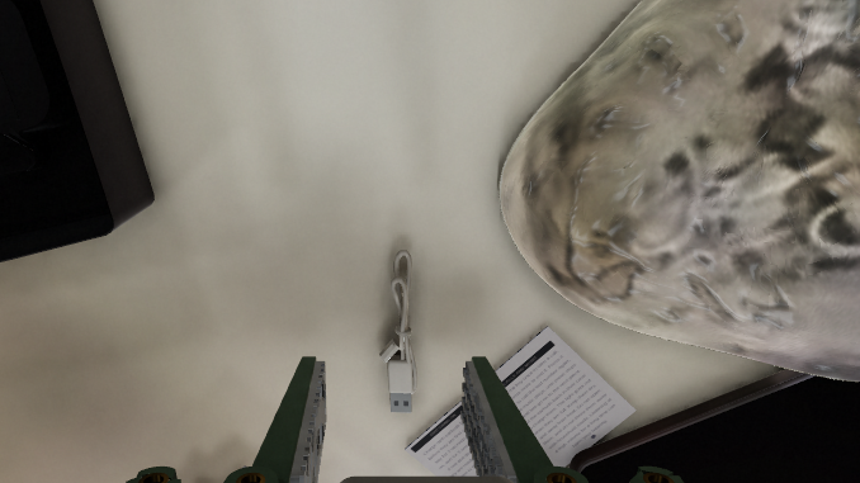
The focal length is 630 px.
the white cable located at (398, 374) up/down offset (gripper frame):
2 centimeters down.
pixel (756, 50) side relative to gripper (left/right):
Right.
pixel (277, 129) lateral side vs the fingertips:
Left.
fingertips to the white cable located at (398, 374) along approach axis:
5 centimeters.
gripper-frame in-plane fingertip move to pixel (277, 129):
4 centimeters left / 8 centimeters up.
